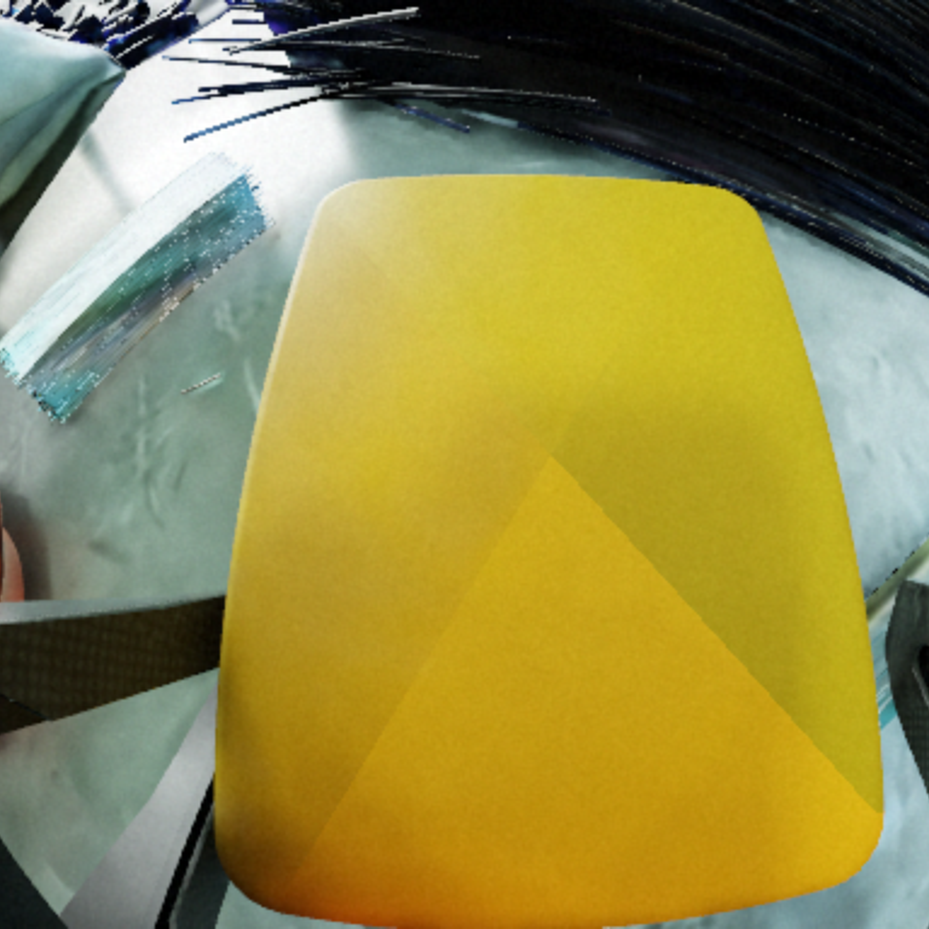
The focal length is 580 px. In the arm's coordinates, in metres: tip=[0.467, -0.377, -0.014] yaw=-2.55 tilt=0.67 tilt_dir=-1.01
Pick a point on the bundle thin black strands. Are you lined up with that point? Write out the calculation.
Bundle thin black strands: pixel (743, 88)
Where the gripper would land if lowered vertically: (574, 663)
Gap right in the image ≈ 0.062 m
Gap up in the image ≈ 0.173 m
Image right, in the arm's axes = (cos(yaw), sin(yaw)) = (cos(-2.55), sin(-2.55)) = (-0.830, -0.558)
Image up, in the arm's axes = (-sin(yaw), cos(yaw)) = (0.558, -0.830)
Move = gap right * image right + gap up * image up = 0.062 * (-0.830, -0.558) + 0.173 * (0.558, -0.830) = (0.045, -0.178) m
New position = tip + move = (0.467, -0.377) + (0.045, -0.178) = (0.512, -0.555) m
Length of the move = sqrt(0.045^2 + (-0.178)^2) = 0.184 m
Lined up (within 0.02 m)? 0.184 >= 0.02, so no
